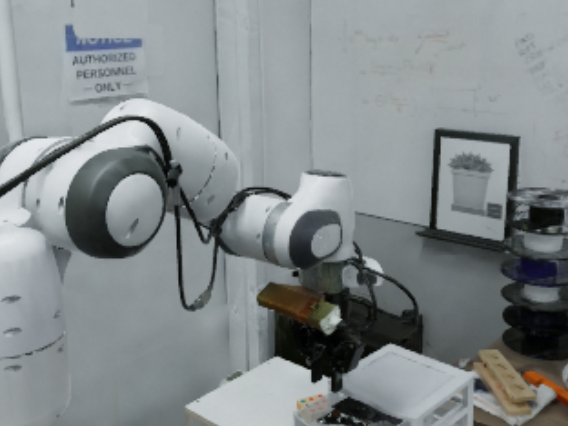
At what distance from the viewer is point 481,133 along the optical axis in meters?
2.10

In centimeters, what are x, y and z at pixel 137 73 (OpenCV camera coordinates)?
(-44.4, -42.2, 204.5)

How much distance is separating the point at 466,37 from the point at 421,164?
0.43m

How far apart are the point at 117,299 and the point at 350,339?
1228 millimetres

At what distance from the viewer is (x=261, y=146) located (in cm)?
232.8

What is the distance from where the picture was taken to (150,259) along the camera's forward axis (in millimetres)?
2223

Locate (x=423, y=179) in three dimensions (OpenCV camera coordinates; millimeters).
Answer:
(450, -114, 2281)

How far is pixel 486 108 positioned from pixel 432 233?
0.44 m

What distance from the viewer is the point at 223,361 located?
8.464 feet

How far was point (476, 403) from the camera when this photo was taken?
164.9cm

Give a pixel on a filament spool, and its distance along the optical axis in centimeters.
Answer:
(530, 268), 184.6 centimeters

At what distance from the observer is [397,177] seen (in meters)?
2.34

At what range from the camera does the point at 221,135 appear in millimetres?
2366

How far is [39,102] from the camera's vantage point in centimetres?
182.2
